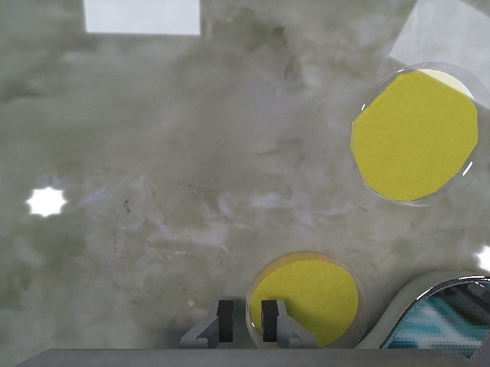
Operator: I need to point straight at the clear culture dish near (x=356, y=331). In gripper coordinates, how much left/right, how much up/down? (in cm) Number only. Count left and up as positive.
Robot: -7.8, -2.3
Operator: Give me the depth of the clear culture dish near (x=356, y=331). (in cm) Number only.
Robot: 16.9
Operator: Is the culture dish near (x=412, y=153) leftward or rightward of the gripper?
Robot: right
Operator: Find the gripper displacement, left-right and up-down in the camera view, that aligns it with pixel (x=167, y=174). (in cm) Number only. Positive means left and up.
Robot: 5.3, 8.8
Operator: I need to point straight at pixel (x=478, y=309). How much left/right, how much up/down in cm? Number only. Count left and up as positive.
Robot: -17.1, -1.3
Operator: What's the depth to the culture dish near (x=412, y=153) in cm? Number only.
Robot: 15.5
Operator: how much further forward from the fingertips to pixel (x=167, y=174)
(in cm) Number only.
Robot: 1.5
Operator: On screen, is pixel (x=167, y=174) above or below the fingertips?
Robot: above
